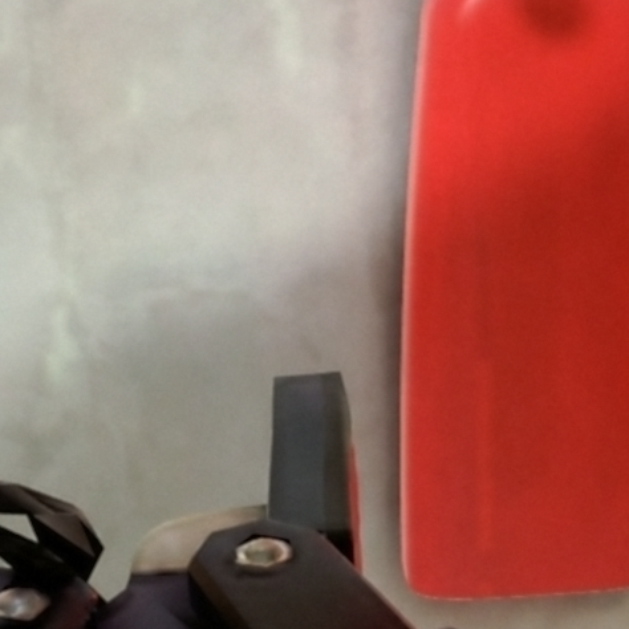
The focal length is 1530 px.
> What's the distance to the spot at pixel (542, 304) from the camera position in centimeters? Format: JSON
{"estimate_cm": 23.1}
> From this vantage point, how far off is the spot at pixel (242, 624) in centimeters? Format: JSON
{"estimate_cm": 11.1}
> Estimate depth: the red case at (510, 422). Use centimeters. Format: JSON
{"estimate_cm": 23.8}
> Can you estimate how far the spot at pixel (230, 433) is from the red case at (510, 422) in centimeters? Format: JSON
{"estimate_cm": 5.0}
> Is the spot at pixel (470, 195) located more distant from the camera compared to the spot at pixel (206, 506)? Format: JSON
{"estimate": false}
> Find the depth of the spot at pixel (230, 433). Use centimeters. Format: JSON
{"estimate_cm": 26.0}
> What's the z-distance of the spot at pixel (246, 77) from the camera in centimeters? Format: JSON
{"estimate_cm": 23.7}
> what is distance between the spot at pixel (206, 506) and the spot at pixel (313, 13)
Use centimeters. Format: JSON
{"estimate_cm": 8.6}
